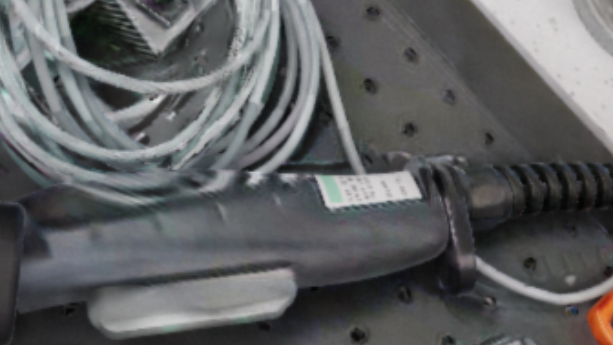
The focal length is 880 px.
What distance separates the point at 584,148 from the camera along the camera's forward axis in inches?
15.52

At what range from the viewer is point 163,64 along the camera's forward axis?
0.361m

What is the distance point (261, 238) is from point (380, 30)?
0.424ft

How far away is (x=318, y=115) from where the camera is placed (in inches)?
14.37

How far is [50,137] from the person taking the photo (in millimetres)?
299

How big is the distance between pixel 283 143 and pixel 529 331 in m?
0.125

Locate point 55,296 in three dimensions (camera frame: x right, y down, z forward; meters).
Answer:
(-0.082, 0.041, 0.292)

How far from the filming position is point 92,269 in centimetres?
28.4

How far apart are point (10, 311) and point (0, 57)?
0.082 metres

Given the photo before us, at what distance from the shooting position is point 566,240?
1.195ft

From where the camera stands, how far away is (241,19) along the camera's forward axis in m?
0.333

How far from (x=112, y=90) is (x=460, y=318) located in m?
0.166

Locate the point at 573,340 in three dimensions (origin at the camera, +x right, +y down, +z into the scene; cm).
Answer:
(10.8, 6.8, 35.0)

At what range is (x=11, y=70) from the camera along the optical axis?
29.4cm

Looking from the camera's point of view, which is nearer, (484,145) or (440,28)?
(484,145)

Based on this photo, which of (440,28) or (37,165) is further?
(440,28)

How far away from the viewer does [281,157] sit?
0.348 m

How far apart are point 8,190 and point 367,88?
15.3cm

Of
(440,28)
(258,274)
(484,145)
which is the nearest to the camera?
(258,274)

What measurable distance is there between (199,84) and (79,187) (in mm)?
55

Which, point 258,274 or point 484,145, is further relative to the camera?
point 484,145

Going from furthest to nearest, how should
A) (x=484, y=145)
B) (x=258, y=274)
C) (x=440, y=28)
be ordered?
1. (x=440, y=28)
2. (x=484, y=145)
3. (x=258, y=274)

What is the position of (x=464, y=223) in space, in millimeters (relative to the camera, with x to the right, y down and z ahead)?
(58, 19, 320)
